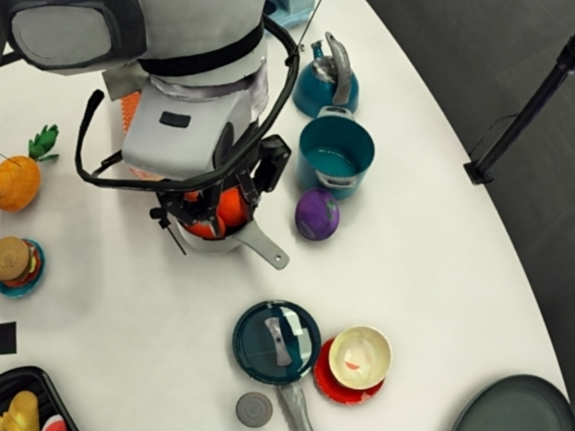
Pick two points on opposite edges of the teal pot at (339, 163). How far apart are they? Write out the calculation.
Physical size ~ 11.5 cm
Opposite edges: (298, 140), (370, 165)
Apparent size = sqrt((370 - 298)**2 + (165 - 140)**2) = 76 px
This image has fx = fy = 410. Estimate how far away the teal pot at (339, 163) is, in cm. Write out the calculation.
Distance from the camera = focal length * physical size / apparent size = 410 * 11.5 / 76 = 62.0 cm
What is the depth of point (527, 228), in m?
1.071
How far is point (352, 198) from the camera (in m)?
0.629
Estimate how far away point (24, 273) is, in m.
0.530
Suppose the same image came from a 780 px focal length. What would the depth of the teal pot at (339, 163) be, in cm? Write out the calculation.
Distance from the camera = focal length * physical size / apparent size = 780 * 11.5 / 76 = 118.0 cm
